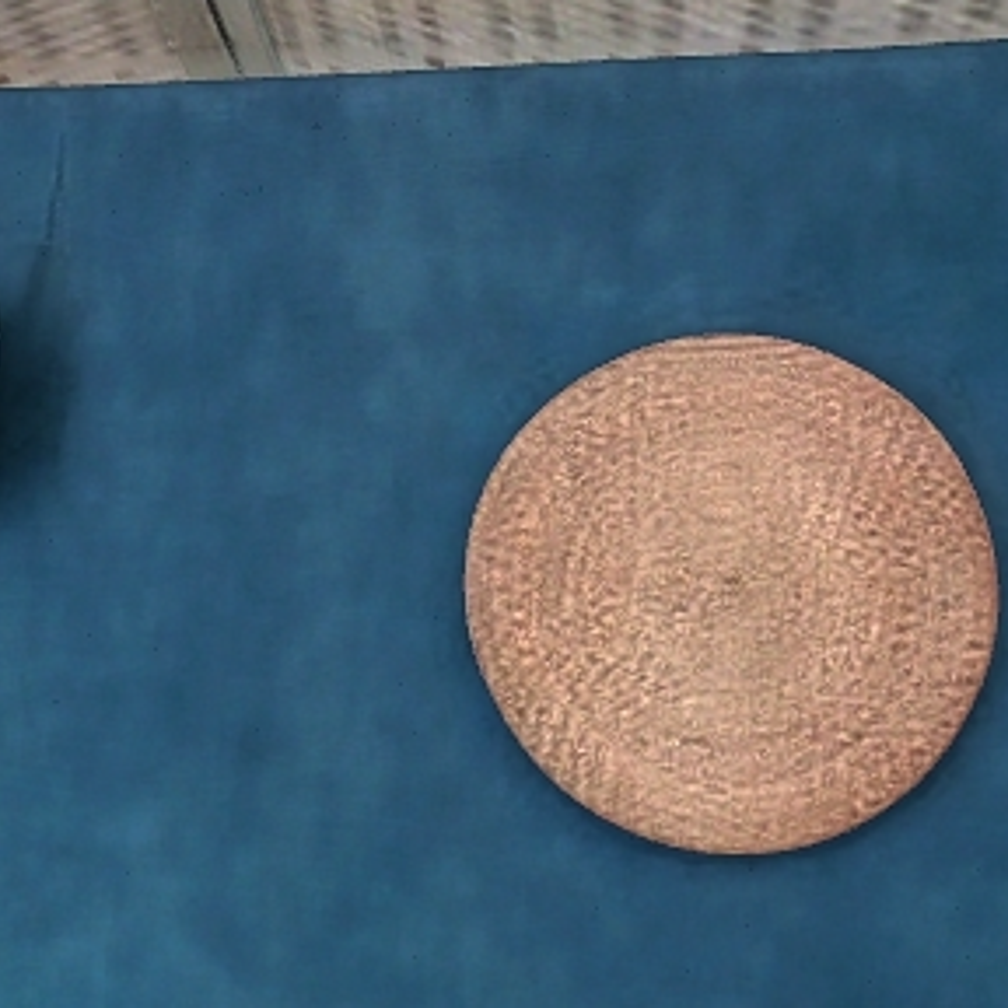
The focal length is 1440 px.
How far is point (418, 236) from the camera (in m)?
0.467
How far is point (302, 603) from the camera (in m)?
0.430
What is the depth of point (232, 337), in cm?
45.8
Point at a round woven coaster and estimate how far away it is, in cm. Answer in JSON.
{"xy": [806, 596], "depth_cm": 41.9}
